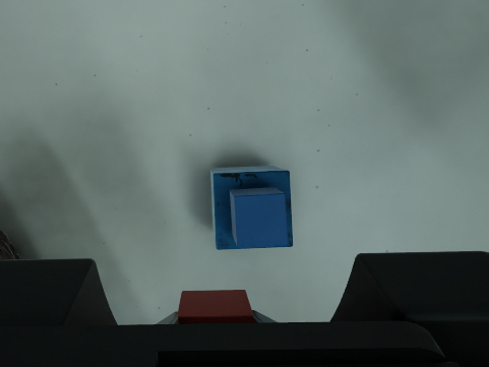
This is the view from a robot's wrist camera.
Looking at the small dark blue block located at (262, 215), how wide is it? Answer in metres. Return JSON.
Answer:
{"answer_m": 0.031}
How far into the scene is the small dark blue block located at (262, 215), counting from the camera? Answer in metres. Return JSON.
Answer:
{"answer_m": 0.207}
